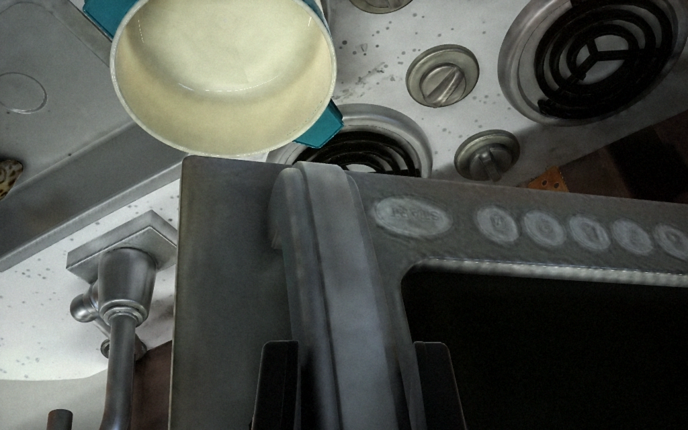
What lateral correction lines the TCP up with the tap spout at 115,394? Give it in cm. Round it.
17 centimeters to the left

What lateral correction lines the TCP up with the stove knob at 492,158? Give it in cm. Round it.
11 centimeters to the right

Looking down the gripper's axis, how far ahead of the tips is the stove knob at 492,158? Give it in cm. Round it.
~40 centimeters

How far does the TCP still need to travel forward to reach the level of the tap spout at 115,394? Give it in cm. Round it.
~27 centimeters

